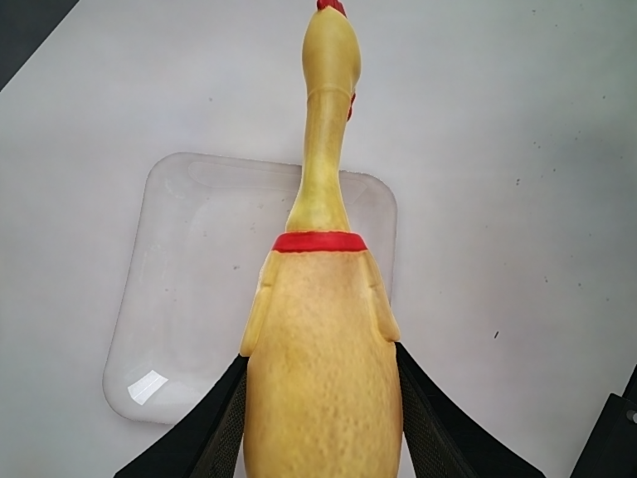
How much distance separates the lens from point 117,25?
10.02 inches

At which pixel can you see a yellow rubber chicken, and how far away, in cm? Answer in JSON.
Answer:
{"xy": [341, 373], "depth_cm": 9.1}

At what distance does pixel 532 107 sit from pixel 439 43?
0.401 ft

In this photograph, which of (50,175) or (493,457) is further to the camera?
(50,175)

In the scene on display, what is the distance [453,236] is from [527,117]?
0.507 feet

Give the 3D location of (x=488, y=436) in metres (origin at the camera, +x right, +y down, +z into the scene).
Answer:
(0.057, 0.066, 0.077)

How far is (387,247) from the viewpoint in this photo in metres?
0.203

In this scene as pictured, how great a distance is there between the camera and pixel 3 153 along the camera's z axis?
236 mm

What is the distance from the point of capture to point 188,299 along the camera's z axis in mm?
213

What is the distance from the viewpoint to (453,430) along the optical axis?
7.9 cm

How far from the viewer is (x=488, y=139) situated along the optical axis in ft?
0.788

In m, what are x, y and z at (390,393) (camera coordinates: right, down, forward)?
(0.031, 0.068, 0.100)

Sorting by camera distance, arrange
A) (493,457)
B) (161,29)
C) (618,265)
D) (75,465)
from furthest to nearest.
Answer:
1. (161,29)
2. (618,265)
3. (75,465)
4. (493,457)

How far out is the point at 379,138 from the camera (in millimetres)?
240

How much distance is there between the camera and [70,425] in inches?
8.08

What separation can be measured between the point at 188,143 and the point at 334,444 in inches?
10.70

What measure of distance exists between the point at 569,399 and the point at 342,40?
346mm

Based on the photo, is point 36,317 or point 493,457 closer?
point 493,457
